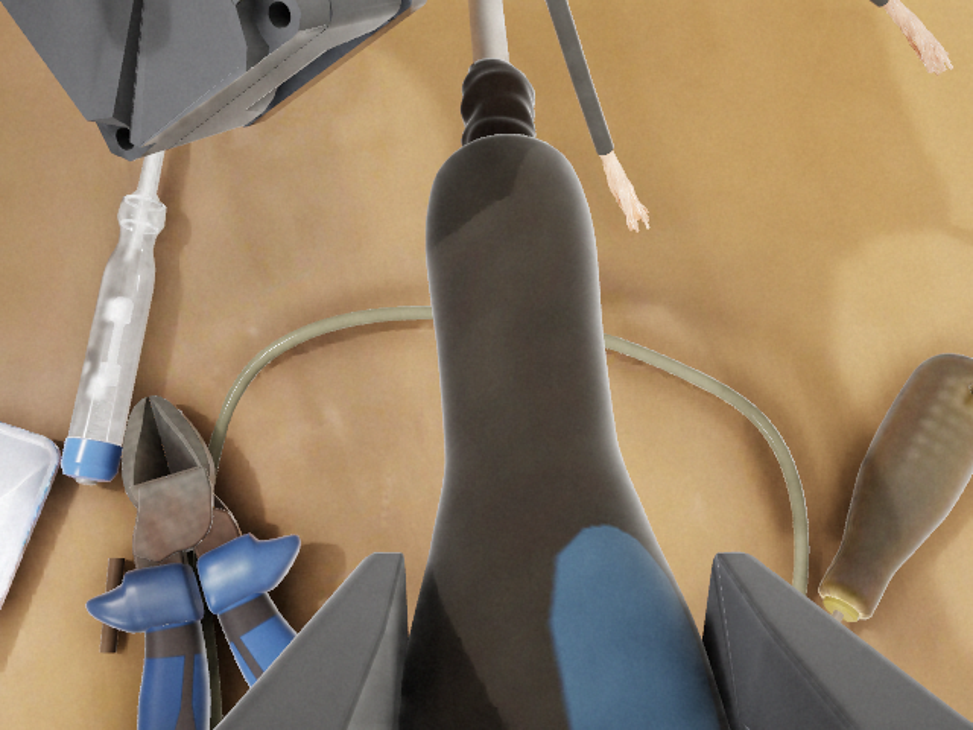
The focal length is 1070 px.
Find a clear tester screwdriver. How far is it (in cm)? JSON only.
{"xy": [99, 450], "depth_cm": 26.2}
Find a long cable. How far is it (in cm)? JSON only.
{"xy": [798, 554], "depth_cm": 28.4}
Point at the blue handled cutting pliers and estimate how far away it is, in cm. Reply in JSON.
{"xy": [178, 685], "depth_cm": 24.8}
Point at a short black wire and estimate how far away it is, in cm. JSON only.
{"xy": [622, 193], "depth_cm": 24.4}
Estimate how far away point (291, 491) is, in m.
0.280
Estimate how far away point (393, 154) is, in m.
0.300
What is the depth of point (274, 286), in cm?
28.9
